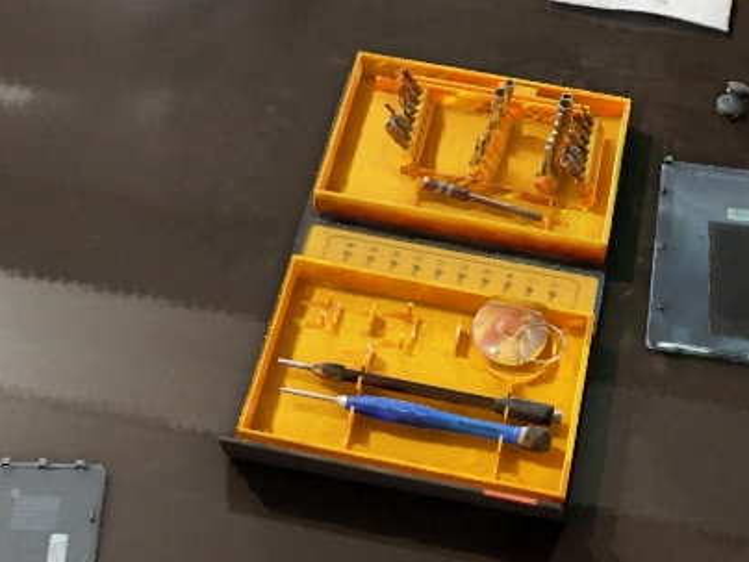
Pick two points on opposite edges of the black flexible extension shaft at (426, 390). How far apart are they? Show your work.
Actual span: about 13.2 cm
Edges: (278, 361), (561, 418)
Span in the image = sqrt((561 - 278)^2 + (418 - 361)^2) = 289 px
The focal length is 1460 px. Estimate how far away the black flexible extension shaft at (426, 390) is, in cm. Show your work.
Depth = focal length * actual span / span in the image = 1460 * 13.2 / 289 = 66.7 cm
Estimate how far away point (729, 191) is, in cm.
74.7
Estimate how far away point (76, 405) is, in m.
0.668
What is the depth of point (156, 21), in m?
0.810
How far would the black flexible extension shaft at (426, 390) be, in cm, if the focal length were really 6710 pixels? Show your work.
Depth = focal length * actual span / span in the image = 6710 * 13.2 / 289 = 306.5 cm
